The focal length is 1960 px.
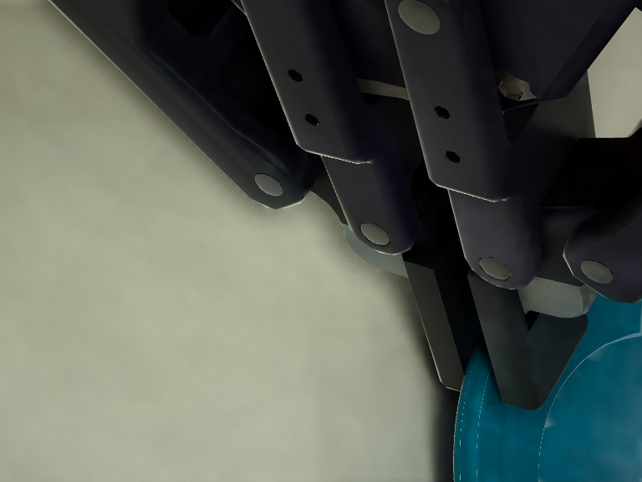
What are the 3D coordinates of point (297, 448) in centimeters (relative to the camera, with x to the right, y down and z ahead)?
(-0.4, 3.5, 32.9)

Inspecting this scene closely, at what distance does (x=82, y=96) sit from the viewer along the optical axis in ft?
1.08

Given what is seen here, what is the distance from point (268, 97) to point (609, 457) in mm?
91

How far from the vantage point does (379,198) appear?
29.8cm

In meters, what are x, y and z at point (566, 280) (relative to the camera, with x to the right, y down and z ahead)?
(0.037, 0.006, 0.299)

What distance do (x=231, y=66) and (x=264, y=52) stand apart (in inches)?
1.55

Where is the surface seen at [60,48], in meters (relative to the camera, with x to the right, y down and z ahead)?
(-0.044, -0.032, 0.328)

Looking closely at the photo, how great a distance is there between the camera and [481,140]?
0.27 meters

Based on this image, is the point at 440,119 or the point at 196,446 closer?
the point at 440,119

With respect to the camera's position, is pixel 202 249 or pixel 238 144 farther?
pixel 202 249

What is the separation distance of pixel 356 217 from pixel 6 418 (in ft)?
0.21

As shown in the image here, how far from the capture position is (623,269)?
0.919 feet

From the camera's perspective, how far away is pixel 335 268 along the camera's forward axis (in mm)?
341

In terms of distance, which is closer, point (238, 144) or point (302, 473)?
point (238, 144)

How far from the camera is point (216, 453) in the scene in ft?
1.06

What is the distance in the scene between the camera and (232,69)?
1.037 ft

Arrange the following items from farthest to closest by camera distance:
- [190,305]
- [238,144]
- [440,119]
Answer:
[190,305] > [238,144] > [440,119]

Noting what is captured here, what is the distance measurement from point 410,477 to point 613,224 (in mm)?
81

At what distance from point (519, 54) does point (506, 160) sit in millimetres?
20

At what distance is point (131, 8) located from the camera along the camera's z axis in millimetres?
293

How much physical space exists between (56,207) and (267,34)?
0.06 meters

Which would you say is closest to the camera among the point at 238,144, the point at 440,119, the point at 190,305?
the point at 440,119

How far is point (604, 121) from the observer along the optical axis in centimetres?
37.7
